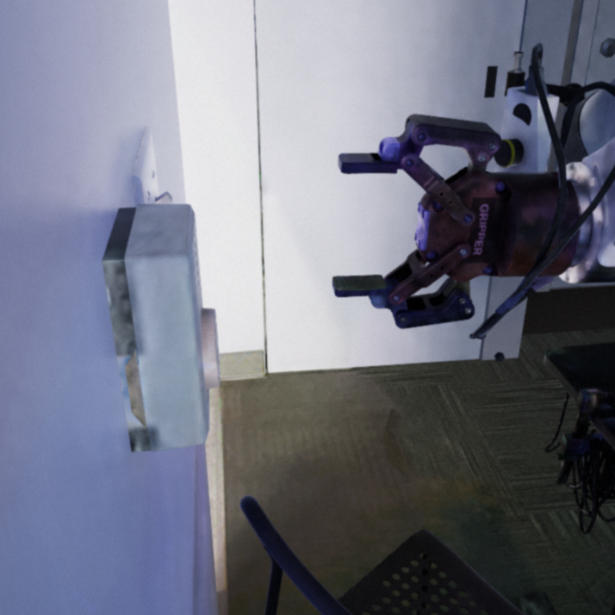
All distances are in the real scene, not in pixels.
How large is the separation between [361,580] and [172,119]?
797 millimetres

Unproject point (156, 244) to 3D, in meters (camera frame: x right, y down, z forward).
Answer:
(-0.072, -0.030, 0.343)

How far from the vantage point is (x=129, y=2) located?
0.50m

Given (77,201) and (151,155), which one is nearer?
(77,201)

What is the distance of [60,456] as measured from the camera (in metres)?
0.23

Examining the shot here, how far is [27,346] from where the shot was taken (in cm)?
20.4

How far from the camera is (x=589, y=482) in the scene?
1184 mm

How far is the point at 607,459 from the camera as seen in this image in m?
1.14

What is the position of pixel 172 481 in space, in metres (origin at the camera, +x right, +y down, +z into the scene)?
(-0.113, 0.146, 0.607)

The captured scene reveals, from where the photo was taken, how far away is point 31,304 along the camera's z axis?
0.21 metres

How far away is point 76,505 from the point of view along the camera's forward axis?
0.25m

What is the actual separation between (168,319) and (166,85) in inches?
20.79

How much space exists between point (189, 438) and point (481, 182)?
0.853 ft

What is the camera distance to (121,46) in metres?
0.44

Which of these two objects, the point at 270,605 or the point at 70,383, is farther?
the point at 270,605

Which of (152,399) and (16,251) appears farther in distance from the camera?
(152,399)

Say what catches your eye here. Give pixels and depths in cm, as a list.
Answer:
- light switch (145, 181): 48.1 cm
- black chair (282, 555): 82.2 cm
- thermostat dial (213, 348): 37.7 cm

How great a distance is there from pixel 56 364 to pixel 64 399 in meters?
0.01
